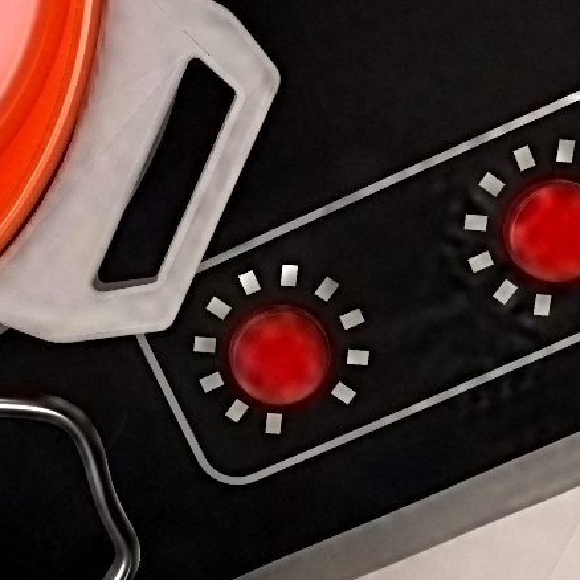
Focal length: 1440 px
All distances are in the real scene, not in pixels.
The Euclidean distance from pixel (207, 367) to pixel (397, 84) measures 1.6in.
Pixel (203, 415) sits 7.1in from the camera.
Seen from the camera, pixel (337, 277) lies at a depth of 7.0in.
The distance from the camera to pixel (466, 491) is 7.3in.
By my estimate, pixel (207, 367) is 7.1in from the camera.
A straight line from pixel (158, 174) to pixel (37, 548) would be 2.0in long.
